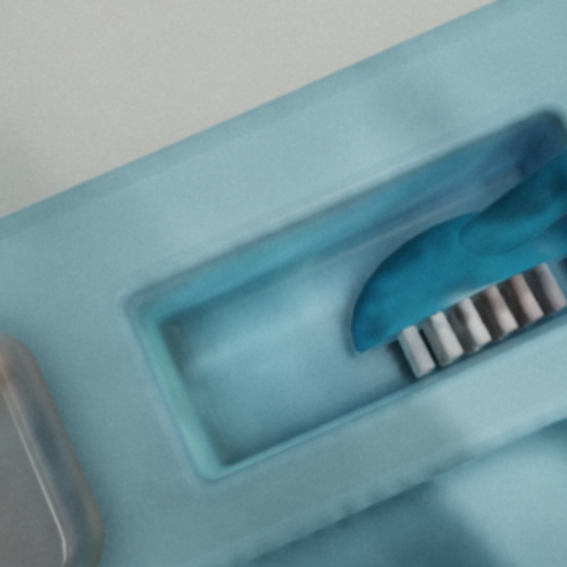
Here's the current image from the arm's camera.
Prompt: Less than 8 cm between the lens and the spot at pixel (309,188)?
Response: no

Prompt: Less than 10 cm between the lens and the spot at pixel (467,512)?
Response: no

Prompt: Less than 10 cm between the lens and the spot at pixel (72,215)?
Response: no

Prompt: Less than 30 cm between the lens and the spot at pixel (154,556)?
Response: yes

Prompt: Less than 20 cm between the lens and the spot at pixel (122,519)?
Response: yes

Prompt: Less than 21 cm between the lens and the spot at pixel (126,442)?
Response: yes

